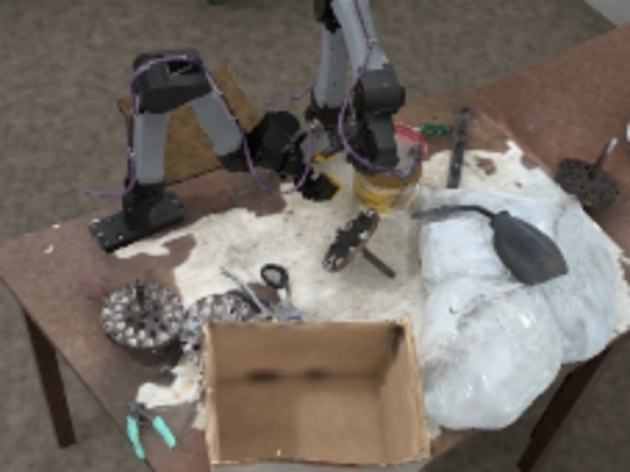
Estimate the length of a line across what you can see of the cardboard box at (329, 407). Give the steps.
Real size ≈ 37.5 cm
Edge pixels: (205, 418), (424, 400)
Size in pixels = sqrt((424 - 205)^2 + (418 - 400)^2) = 220 px
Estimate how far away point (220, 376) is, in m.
1.94
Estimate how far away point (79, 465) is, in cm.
275.3
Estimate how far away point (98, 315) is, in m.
2.01
